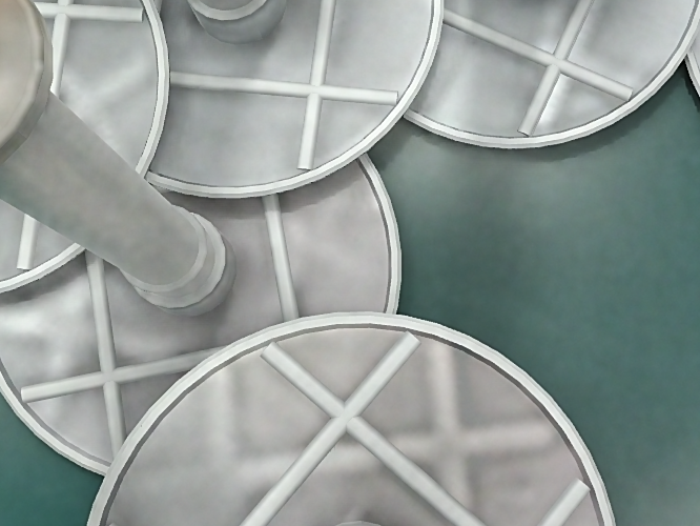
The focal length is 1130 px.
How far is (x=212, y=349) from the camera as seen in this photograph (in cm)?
25.9

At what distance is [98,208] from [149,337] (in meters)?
0.091

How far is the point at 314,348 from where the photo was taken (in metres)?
0.211

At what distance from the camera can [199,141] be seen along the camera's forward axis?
0.866ft

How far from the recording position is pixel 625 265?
0.851 ft

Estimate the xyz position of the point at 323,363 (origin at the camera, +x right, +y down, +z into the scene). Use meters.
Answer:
(-0.005, 0.018, 0.211)

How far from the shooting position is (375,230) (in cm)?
26.2

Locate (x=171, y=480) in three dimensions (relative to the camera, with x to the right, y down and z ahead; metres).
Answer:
(-0.031, 0.038, 0.209)

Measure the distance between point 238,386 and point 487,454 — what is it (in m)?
0.047

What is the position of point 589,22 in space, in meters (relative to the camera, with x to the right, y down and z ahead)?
(0.057, -0.058, 0.264)

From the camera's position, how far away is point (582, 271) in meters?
0.260

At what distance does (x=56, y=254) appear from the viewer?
0.857ft

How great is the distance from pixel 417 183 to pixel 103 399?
0.281 ft

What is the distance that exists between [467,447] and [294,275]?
2.75 inches

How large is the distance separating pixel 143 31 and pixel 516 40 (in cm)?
8.7

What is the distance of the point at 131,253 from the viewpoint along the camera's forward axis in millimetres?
203

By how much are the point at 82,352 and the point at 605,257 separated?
4.77 inches

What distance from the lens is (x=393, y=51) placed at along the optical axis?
26.3 cm
